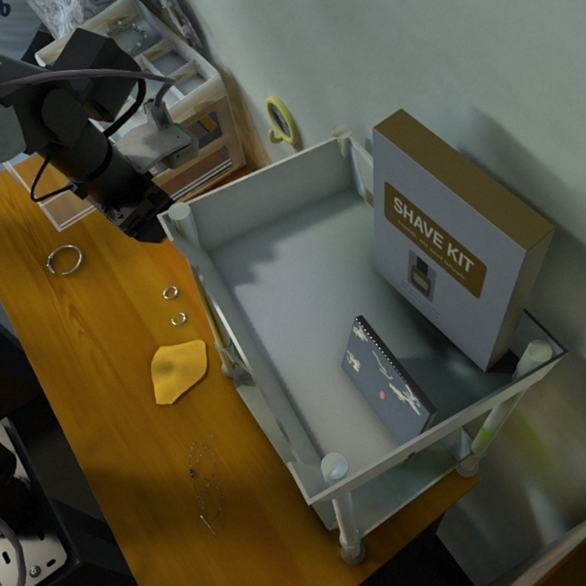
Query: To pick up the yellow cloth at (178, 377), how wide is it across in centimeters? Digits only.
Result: 6.8
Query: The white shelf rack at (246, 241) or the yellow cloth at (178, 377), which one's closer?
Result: white shelf rack
